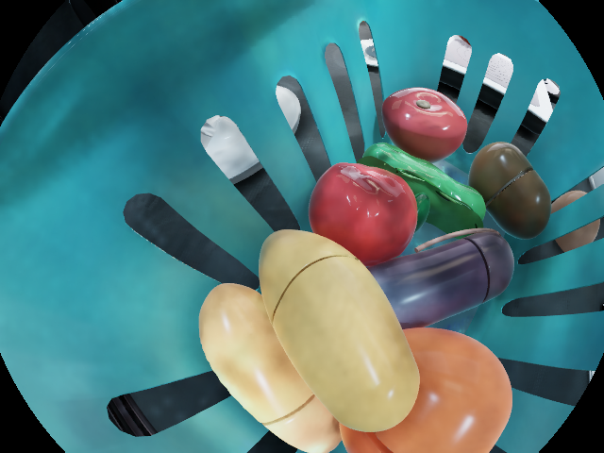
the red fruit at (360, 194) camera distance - 7.6 cm
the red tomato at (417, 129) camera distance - 9.7 cm
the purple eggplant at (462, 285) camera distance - 6.9 cm
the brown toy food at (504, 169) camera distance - 7.7 cm
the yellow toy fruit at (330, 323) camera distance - 4.4 cm
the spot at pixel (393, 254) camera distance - 8.2 cm
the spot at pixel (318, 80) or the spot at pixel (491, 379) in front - The spot at pixel (491, 379)
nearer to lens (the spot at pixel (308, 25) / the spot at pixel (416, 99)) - The spot at pixel (308, 25)
